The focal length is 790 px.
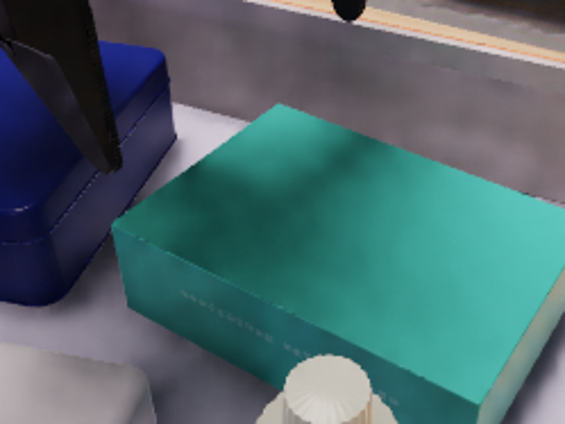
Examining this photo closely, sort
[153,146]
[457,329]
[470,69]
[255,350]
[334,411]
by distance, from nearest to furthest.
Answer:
1. [334,411]
2. [457,329]
3. [255,350]
4. [470,69]
5. [153,146]

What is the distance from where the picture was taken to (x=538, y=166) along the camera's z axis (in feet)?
0.755

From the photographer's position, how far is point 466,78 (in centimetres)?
22.4

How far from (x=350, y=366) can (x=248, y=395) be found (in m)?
0.085

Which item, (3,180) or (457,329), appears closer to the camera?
(457,329)

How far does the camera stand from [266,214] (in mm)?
188

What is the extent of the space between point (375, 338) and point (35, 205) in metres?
0.085

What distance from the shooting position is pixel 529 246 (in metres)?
0.176

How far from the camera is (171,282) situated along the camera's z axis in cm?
18.4

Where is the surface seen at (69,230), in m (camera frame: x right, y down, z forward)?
(-0.052, 0.004, 0.204)

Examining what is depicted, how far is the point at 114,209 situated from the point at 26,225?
1.56 inches

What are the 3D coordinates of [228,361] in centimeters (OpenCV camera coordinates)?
(-1.2, 3.5, 18.8)

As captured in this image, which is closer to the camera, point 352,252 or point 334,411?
point 334,411

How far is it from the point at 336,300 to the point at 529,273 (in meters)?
0.043

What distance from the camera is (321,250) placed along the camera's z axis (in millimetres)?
177

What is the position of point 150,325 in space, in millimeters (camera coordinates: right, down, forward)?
(-32, 28, 200)

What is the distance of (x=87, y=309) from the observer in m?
0.205

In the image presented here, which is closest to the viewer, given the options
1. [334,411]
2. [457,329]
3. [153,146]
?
[334,411]

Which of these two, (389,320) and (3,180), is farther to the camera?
(3,180)

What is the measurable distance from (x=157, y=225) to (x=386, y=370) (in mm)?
64

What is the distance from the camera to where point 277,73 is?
0.255 metres

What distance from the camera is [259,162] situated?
0.670ft
